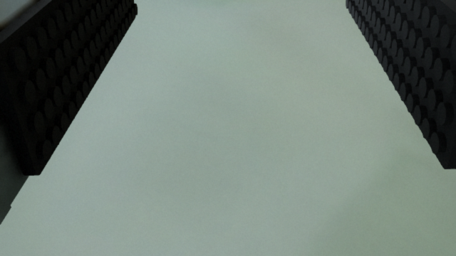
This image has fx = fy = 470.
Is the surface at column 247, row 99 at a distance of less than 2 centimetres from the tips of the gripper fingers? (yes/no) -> no
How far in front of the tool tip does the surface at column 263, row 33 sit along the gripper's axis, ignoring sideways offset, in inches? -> approximately 2.9 inches
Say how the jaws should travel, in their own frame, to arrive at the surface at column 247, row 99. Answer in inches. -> right 0.1 inches; down 1.6 inches; forward 0.2 inches
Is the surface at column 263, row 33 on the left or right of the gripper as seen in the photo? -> right
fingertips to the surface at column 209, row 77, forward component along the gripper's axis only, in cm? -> approximately 1.4 centimetres
